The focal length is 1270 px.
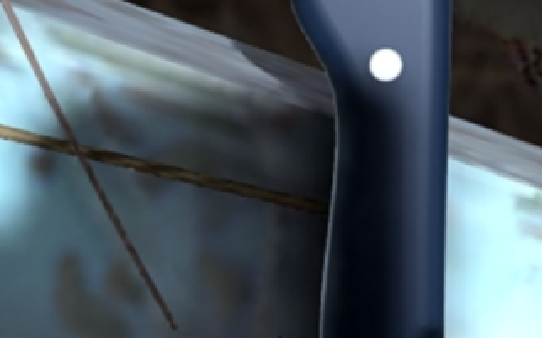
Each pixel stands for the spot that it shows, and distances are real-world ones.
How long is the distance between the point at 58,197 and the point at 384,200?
0.047 metres

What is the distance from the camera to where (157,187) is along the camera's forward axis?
0.582 feet

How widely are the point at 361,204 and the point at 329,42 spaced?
0.069ft

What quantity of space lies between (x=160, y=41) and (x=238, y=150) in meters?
0.024

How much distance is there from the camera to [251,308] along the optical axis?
0.590ft

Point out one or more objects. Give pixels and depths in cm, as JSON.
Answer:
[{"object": "black handled knife", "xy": [352, 2], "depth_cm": 15.8}]

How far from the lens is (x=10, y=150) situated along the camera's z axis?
0.581 feet

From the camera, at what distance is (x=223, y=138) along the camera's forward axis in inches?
6.92

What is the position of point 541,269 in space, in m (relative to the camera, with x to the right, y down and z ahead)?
(0.038, 0.014, 0.177)

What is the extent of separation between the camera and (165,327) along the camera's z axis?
0.181 m

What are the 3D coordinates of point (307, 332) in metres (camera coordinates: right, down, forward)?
(0.005, 0.023, 0.180)

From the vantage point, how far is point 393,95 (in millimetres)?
159

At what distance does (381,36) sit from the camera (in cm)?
15.8

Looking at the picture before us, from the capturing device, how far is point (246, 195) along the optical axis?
175 mm
